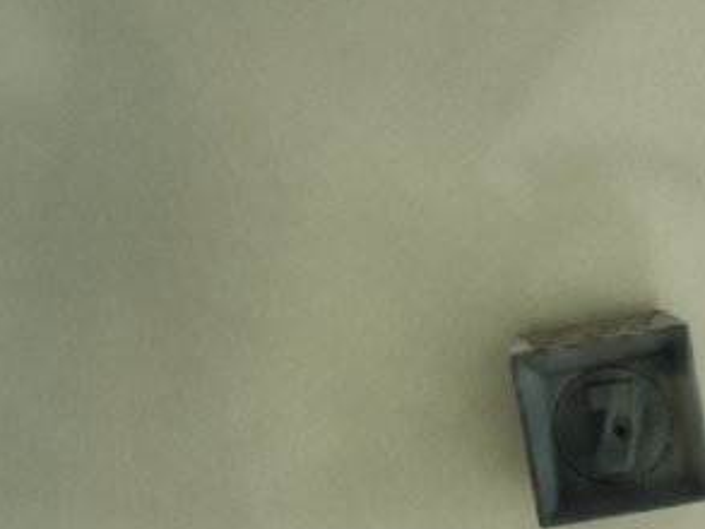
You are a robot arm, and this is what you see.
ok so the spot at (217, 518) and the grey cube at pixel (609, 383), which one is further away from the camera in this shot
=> The spot at (217, 518).
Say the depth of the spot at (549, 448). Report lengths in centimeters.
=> 28.1 centimeters.
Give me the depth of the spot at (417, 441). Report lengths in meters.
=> 0.340 meters.
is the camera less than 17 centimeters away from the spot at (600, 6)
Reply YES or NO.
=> NO.
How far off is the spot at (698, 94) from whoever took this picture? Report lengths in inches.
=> 12.6 inches.
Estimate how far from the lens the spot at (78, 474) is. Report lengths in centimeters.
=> 36.3 centimeters.
